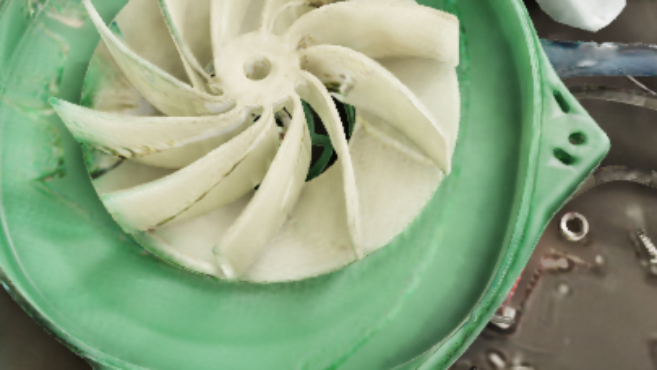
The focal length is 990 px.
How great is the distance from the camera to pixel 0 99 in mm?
341

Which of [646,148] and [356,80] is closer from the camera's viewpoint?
[356,80]

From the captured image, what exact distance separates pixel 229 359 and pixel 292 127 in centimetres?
7.6

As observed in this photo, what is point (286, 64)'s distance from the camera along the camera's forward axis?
1.037 feet

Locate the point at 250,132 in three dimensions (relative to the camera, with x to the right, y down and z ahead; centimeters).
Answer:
(-2.4, -1.6, 30.6)

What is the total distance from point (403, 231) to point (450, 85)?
0.052 meters

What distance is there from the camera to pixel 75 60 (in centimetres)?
34.8

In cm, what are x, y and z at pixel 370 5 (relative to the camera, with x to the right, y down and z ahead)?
(1.4, -5.8, 31.9)

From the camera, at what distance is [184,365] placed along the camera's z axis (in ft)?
1.026

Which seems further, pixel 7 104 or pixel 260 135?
pixel 7 104

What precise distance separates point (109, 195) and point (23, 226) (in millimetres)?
48

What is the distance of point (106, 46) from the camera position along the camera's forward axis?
344 mm

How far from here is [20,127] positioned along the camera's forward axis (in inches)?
13.36

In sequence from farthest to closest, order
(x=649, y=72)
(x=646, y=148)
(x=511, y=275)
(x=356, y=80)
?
(x=646, y=148), (x=649, y=72), (x=356, y=80), (x=511, y=275)

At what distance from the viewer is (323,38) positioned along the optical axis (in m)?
0.331

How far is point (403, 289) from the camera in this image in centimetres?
32.1

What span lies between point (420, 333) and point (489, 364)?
0.124 ft

